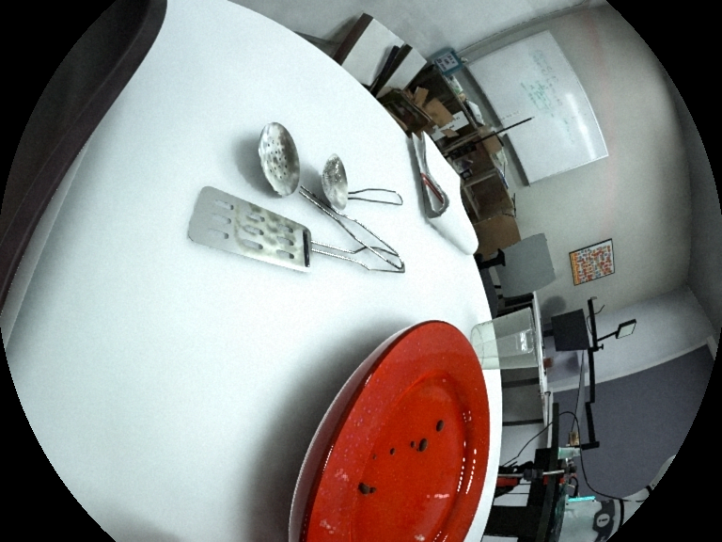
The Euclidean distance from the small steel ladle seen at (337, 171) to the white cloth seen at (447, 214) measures 184 mm.
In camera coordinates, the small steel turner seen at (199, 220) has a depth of 99 mm.
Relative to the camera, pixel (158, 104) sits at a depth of 86 mm.
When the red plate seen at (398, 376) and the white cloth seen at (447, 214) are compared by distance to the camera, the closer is the red plate.
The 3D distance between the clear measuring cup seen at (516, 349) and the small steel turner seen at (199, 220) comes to 305 mm.
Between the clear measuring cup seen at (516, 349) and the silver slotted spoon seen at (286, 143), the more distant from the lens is the clear measuring cup.
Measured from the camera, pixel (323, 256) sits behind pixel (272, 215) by 25 mm.
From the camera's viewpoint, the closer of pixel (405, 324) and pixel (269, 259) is pixel (269, 259).
